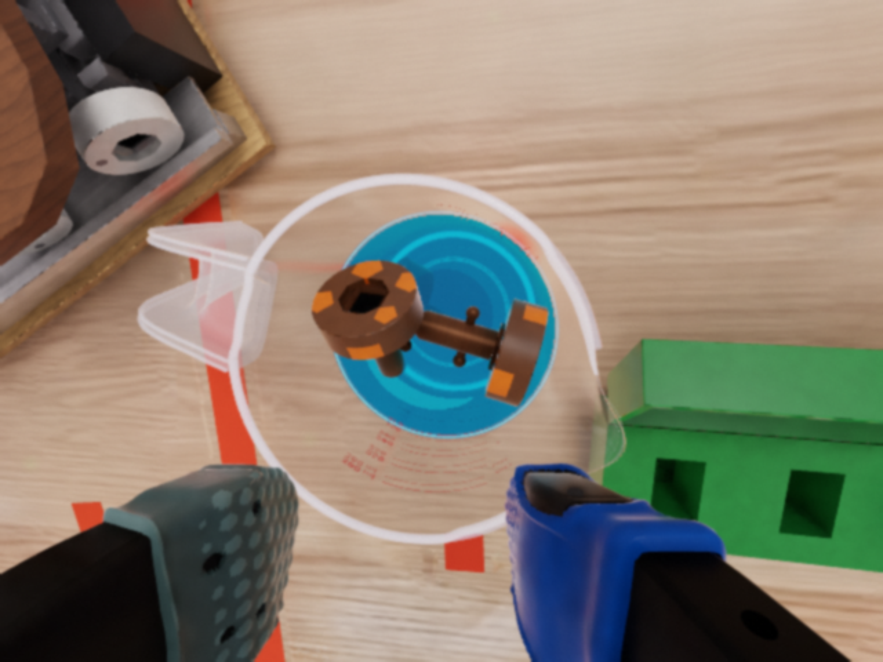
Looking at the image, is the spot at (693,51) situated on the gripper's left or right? right
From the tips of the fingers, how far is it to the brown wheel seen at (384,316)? 62 millimeters
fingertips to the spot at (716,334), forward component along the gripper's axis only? 98 millimeters
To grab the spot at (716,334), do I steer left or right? right
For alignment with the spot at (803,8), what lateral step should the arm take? right by 125 millimeters
